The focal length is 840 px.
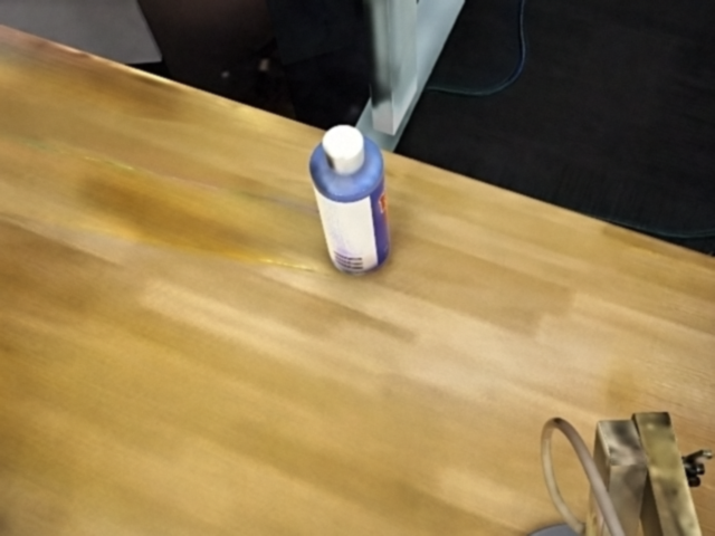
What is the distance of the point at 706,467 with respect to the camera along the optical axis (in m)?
0.613

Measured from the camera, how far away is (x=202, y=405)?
661 mm

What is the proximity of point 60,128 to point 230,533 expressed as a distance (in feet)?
1.346

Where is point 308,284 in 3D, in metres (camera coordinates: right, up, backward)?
(-0.041, -0.014, -0.699)

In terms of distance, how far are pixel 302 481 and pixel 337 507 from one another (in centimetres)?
3.3

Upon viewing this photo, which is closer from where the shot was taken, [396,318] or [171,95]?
[396,318]

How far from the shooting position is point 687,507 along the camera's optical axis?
35.6cm

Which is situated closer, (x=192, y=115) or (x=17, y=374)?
(x=17, y=374)

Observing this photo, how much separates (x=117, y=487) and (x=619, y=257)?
1.440 ft

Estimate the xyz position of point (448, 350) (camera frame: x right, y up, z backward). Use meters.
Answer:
(0.072, -0.065, -0.666)

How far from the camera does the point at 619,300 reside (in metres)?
0.672

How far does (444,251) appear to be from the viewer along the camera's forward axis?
702mm

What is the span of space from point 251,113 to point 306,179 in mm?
90

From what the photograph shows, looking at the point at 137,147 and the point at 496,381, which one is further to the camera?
the point at 137,147

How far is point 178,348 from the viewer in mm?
683

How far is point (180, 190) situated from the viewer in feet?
2.449

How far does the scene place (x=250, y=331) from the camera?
0.685m
